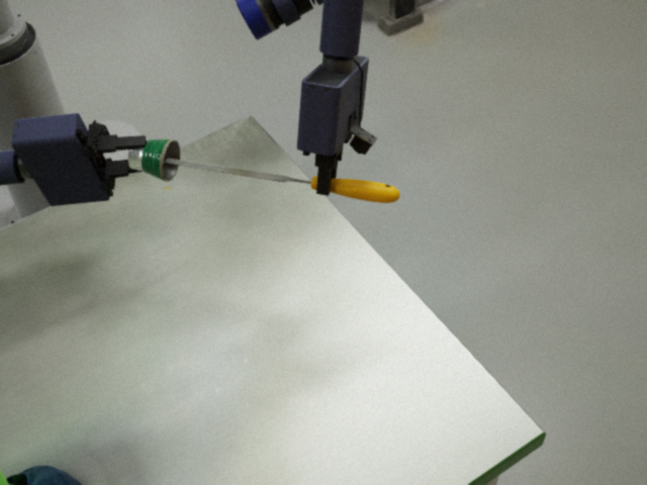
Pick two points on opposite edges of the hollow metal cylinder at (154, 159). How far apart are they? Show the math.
Real size ≈ 5.0 cm
Edge pixels: (154, 139), (154, 176)
Size in the image = 176 − 139 = 37 px
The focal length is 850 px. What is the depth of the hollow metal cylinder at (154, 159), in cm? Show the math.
Depth = focal length × real size ÷ size in the image = 850 × 5.0 ÷ 37 = 114.9 cm
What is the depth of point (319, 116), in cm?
97.2
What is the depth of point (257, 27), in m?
1.281
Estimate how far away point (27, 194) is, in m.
1.805
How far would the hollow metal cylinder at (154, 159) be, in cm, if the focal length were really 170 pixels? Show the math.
Depth = focal length × real size ÷ size in the image = 170 × 5.0 ÷ 37 = 23.0 cm
